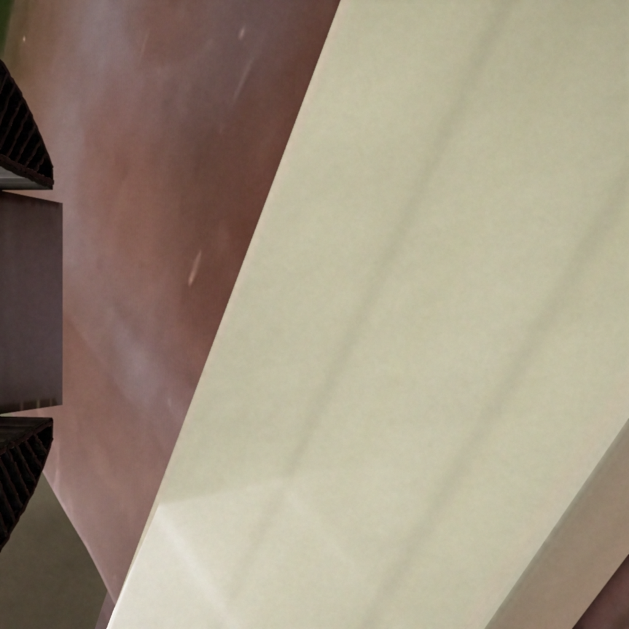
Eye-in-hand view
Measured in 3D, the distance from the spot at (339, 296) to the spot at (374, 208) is 0.5 inches.
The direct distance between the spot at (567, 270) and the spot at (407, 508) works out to 1.4 inches.
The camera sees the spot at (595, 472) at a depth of 2.9 inches.
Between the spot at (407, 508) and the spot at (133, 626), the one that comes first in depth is the spot at (407, 508).
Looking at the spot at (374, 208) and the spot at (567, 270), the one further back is the spot at (374, 208).
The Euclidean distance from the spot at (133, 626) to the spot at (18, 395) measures 2.8 inches.
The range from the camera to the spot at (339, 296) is 4.0 inches.
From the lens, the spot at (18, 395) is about 7.4 inches away.
